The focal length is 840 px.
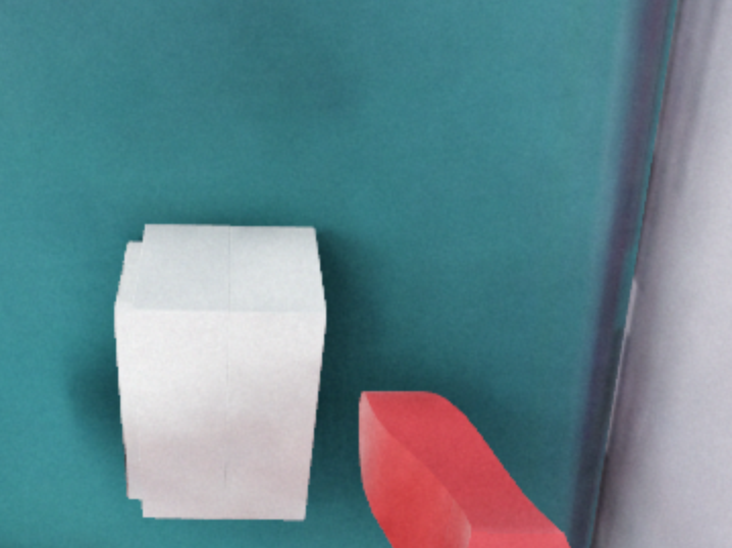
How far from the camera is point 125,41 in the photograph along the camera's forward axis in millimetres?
79

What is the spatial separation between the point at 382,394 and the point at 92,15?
49mm

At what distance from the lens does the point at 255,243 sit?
0.092 metres

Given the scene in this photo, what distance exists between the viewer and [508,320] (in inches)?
4.24

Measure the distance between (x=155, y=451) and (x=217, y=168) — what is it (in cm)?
3.2

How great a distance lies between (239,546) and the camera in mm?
129

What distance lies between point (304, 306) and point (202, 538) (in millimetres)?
60

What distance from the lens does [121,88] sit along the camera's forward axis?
0.082 m

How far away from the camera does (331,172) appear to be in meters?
0.092

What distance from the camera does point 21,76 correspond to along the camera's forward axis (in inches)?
3.15

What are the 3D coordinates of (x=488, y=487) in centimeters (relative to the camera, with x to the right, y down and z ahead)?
(1.0, 1.9, 7.7)

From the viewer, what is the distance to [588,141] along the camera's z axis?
0.307 feet

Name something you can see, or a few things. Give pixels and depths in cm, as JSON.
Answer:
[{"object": "white block", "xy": [233, 408], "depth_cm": 8.9}]

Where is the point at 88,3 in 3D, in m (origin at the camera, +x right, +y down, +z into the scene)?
(-0.027, -0.026, 0.077)
